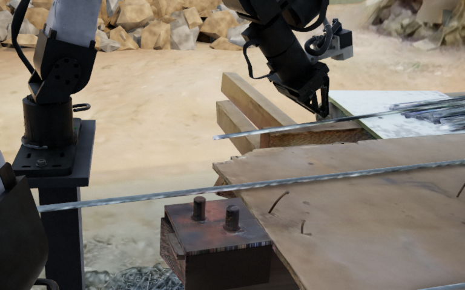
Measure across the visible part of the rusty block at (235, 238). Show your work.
Physical size ~ 9.0 cm
Edges: (182, 248), (267, 233)
Size in pixels = sqrt((267 - 182)**2 + (248 - 233)**2) = 86 px
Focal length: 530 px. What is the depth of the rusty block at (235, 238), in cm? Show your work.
Distance = focal length * physical size / size in pixels = 530 * 9.0 / 86 = 55.5 cm
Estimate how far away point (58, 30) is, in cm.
64.1
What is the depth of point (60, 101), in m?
0.66
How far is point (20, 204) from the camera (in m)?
0.26
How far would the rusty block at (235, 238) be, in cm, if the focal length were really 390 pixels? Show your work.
Distance = focal length * physical size / size in pixels = 390 * 9.0 / 86 = 40.8 cm
